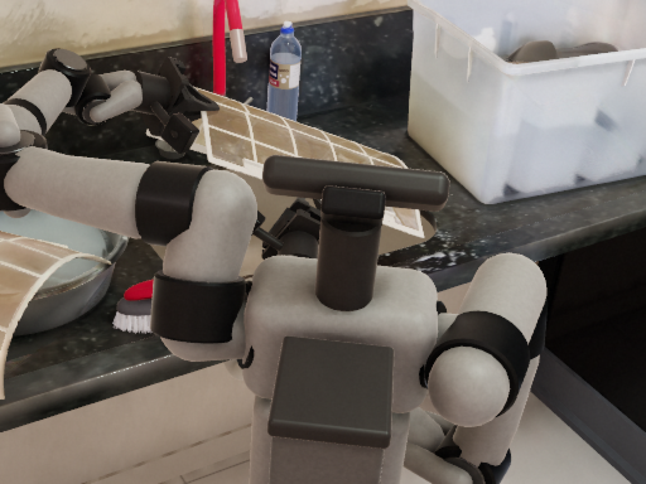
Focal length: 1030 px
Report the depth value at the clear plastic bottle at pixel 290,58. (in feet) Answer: ~6.3 feet
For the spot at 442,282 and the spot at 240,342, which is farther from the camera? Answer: the spot at 442,282
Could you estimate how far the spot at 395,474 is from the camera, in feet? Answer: ~3.7 feet
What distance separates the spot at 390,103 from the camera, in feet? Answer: ~7.1 feet
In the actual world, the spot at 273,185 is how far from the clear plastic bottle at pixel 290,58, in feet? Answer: ~3.2 feet
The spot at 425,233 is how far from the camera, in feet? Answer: ~6.1 feet
